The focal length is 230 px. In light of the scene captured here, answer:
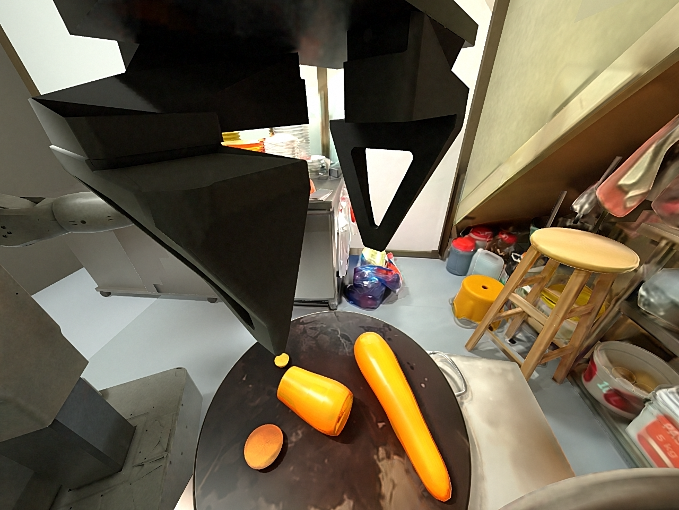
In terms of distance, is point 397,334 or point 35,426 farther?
point 35,426

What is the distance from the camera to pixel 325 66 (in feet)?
0.358

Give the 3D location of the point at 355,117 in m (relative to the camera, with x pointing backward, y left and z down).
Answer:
(-0.067, -0.005, -0.040)

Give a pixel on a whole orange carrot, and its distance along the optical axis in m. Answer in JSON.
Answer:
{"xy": [383, 366], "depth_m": 0.322}

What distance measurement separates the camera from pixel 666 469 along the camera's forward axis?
2.72 inches

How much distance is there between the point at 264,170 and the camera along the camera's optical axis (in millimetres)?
29

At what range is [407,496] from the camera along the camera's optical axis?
0.810ft

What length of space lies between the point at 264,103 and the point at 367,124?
0.060m

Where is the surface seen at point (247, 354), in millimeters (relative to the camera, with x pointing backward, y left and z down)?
(-400, 160, 172)

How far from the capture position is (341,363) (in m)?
0.381

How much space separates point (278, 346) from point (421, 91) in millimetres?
88

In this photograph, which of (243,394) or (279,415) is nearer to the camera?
(279,415)

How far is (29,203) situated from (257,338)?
0.915m

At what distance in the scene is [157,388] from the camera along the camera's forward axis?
865 mm

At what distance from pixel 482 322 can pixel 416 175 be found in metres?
1.280

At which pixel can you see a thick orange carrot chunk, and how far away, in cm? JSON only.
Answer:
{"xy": [320, 410], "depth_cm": 27.8}

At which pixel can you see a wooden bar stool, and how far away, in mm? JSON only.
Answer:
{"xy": [554, 242], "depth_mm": 834}

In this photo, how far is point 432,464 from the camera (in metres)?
0.247

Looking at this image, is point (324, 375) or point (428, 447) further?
point (324, 375)

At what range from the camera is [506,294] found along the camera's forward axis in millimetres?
1002
